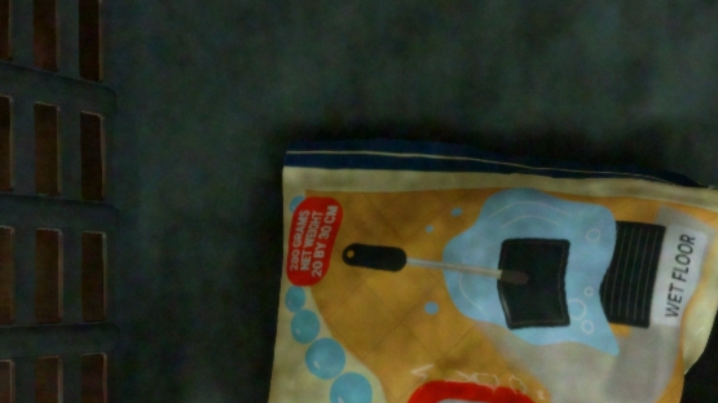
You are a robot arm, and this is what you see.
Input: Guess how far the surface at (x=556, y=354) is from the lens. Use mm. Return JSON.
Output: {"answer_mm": 372}
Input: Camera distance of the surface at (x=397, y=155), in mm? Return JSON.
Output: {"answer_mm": 416}
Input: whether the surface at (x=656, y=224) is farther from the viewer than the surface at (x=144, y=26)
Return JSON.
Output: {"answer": false}
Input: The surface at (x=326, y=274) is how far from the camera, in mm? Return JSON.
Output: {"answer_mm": 402}
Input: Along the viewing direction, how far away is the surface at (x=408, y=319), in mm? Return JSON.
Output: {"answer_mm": 392}
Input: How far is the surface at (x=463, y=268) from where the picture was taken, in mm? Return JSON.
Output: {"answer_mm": 387}
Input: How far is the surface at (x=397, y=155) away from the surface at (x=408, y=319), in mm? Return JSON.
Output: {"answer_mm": 51}
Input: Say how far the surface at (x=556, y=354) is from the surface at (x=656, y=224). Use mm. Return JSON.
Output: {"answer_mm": 43}
